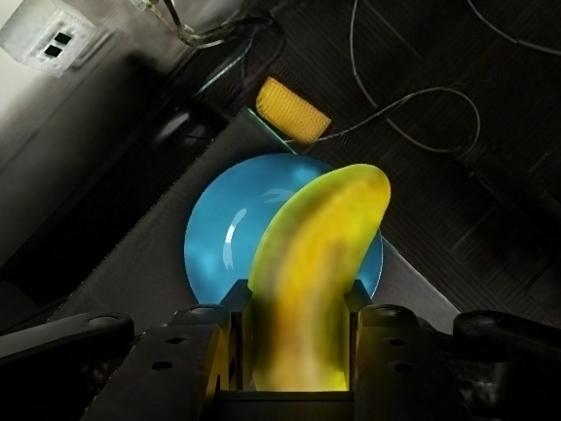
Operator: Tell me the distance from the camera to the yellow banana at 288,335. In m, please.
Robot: Looks like 0.11m.
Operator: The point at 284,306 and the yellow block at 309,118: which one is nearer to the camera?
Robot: The point at 284,306 is the nearer one.
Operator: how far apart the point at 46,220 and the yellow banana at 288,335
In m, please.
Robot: About 0.97m apart.
